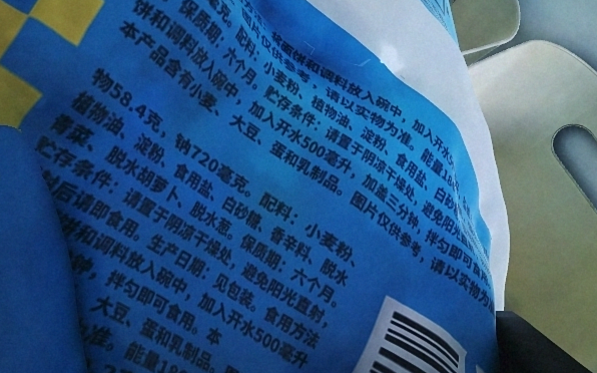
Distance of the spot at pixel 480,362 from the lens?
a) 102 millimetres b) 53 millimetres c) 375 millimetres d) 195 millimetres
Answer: a
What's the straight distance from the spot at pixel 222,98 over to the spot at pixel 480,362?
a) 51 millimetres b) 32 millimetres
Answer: a
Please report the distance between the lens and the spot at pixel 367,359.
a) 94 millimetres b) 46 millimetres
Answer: a
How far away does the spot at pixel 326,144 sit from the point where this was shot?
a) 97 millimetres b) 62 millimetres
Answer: a
